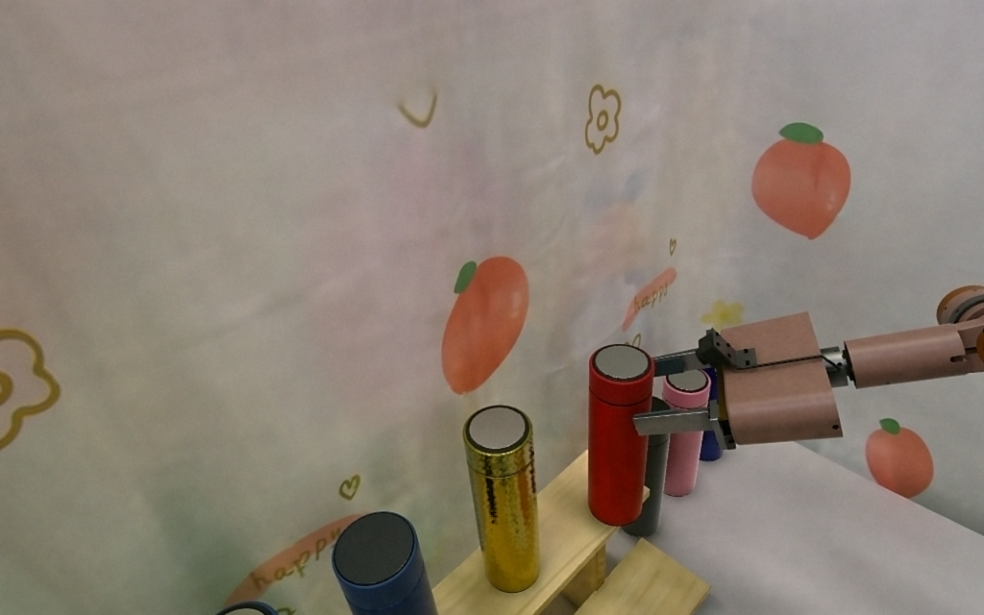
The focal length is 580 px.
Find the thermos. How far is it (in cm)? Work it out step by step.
Location: (513, 526)
Edge pixels: (477, 527), (538, 520)
Apparent size = √((538 − 477)² + (527 − 520)²) = 61 px
True size ≈ 6.1 cm
Distance from the camera = focal length × true size ÷ apparent size = 580 × 6.1 ÷ 61 = 58.0 cm
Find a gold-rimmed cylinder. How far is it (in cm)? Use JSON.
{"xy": [493, 453], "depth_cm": 50.3}
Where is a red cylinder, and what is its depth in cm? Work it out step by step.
Location: (622, 380)
Edge pixels: (589, 375), (653, 375)
Apparent size = 653 − 589 = 64 px
True size ≈ 6.2 cm
Distance from the camera = focal length × true size ÷ apparent size = 580 × 6.2 ÷ 64 = 56.2 cm
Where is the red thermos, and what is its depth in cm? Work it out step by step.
Location: (606, 460)
Edge pixels: (588, 455), (646, 459)
Apparent size = √((646 − 588)² + (459 − 455)²) = 58 px
True size ≈ 6.3 cm
Distance from the camera = focal length × true size ÷ apparent size = 580 × 6.3 ÷ 58 = 63.0 cm
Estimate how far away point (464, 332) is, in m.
0.59
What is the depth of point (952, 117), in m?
0.67
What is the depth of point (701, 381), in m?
0.81
